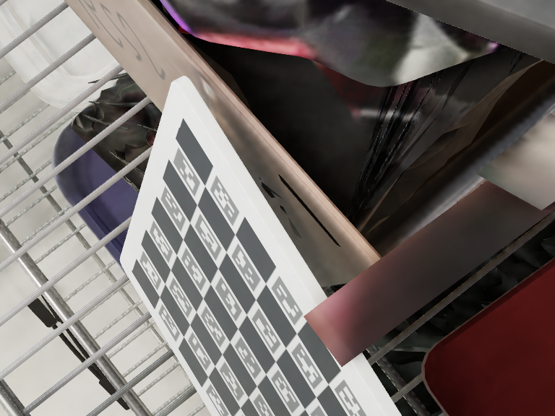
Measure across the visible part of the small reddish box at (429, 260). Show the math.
Actual size ≈ 2.0 cm
Opposite edges: (411, 236), (449, 286)
Size in pixels = sqrt((449 - 411)^2 + (286 - 236)^2) = 63 px
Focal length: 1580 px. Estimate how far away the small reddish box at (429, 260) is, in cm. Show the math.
Depth = focal length * actual size / size in pixels = 1580 * 2.0 / 63 = 50.2 cm
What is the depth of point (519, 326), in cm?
57.6
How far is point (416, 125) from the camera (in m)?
0.569
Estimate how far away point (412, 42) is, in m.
0.535
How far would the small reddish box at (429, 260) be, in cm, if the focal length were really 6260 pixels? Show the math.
Depth = focal length * actual size / size in pixels = 6260 * 2.0 / 63 = 198.7 cm
